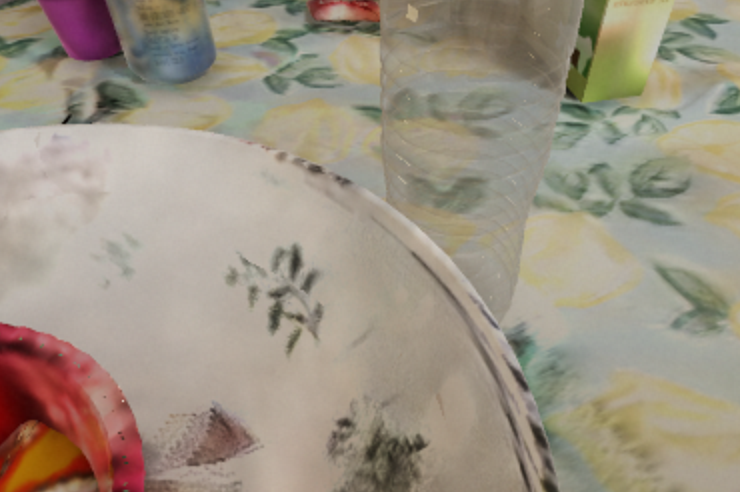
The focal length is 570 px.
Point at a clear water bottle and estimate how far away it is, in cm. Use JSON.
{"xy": [489, 41], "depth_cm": 15.6}
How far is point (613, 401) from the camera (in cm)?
24.7
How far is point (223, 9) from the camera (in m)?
0.52
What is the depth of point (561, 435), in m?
0.24
